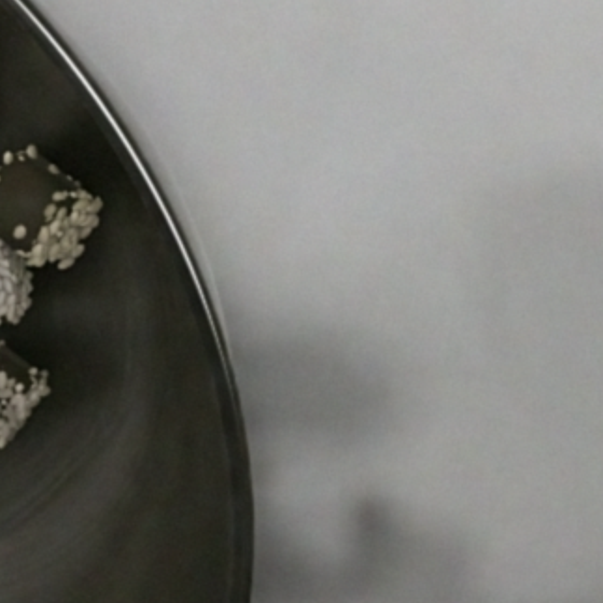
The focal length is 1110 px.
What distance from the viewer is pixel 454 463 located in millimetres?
255

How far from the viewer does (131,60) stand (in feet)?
0.789

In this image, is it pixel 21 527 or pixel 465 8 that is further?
pixel 21 527

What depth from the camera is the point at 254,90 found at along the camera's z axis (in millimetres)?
238

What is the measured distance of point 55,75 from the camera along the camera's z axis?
0.736 feet

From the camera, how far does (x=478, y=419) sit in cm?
25.1

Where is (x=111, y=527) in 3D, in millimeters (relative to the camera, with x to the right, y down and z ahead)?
(-44, 53, 256)

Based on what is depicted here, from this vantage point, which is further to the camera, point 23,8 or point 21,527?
point 21,527

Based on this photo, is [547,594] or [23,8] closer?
[23,8]

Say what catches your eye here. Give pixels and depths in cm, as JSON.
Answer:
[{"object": "grain-covered cube", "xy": [0, 282], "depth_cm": 23.5}]

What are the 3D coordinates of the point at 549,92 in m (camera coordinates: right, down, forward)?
(0.050, -0.042, 0.229)

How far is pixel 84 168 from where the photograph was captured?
23.7 centimetres

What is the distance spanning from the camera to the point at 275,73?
23.6 centimetres

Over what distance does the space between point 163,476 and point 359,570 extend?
5.6cm

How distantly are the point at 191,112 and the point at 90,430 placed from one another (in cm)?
7.7

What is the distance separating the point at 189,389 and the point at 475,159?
0.252ft

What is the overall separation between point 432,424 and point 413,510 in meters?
0.022

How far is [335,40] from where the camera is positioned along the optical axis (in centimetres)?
23.2
